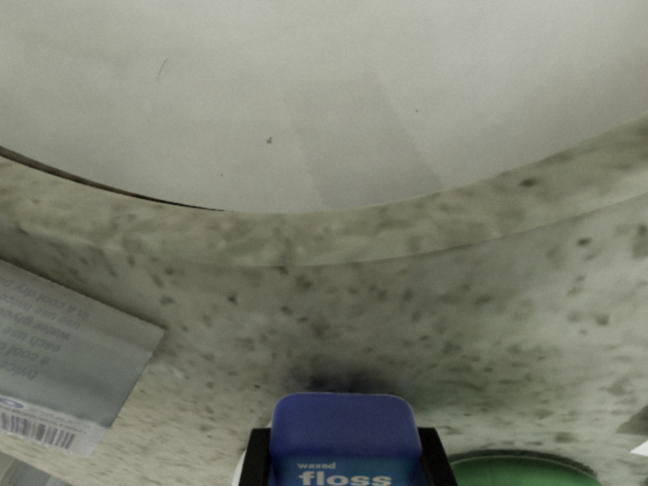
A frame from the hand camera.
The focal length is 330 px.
1. Let me know whether the surface at (580, 352) is farther from the camera than 0.04 m.
[A] No
[B] Yes
[B]
2. hey which is further back, the long box at (10, 354) or the surface at (222, 125)
[A] the surface at (222, 125)
[B] the long box at (10, 354)
[A]
3. Would you say the surface at (145, 243) or the surface at (324, 159) is farther from the camera?
[A] the surface at (324, 159)
[B] the surface at (145, 243)
[A]
4. Report the depth value at the surface at (498, 286).
[A] 0.074 m
[B] 0.158 m
[C] 0.016 m
[D] 0.035 m
[A]
5. Need the closer of the surface at (471, 451) and the surface at (540, 63) to the camera.
[A] the surface at (471, 451)
[B] the surface at (540, 63)
[B]
